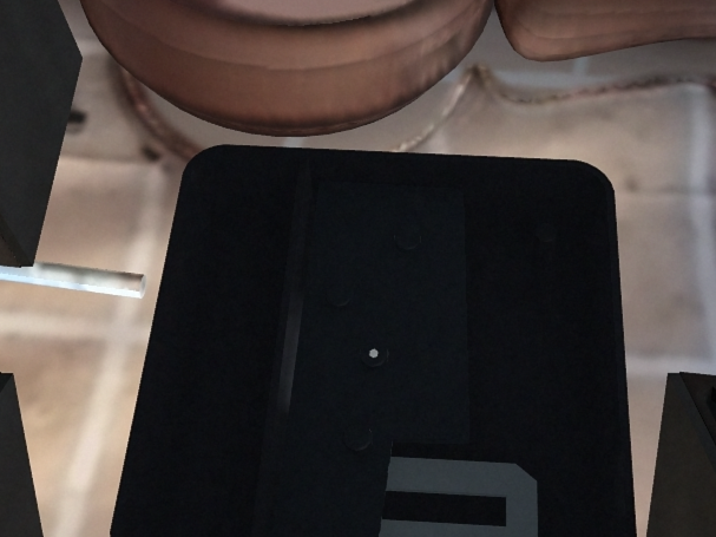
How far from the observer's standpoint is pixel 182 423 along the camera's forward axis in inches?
5.07

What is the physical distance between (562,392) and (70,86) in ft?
0.232

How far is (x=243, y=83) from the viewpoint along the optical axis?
119 millimetres

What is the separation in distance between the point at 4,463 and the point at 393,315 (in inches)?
1.97

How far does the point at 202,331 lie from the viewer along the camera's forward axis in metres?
0.135

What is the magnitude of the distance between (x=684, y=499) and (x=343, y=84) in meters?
0.062

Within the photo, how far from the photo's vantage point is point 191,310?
134 mm

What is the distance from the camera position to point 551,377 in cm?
13.0

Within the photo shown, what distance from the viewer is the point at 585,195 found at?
0.132 metres

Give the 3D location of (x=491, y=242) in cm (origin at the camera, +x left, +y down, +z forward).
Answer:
(-1.9, -0.4, 14.0)

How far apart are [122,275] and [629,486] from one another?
0.219 ft

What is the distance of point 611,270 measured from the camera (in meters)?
0.121

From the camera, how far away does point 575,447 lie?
12.5cm

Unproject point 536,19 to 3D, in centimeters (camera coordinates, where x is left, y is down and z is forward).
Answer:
(-2.4, -3.3, 13.0)

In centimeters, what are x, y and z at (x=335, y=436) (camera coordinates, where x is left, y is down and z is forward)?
(0.3, 2.0, 11.7)

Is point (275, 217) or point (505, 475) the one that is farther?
point (275, 217)

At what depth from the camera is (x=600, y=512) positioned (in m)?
0.120

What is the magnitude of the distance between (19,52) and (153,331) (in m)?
0.039

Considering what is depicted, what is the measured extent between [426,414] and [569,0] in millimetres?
56
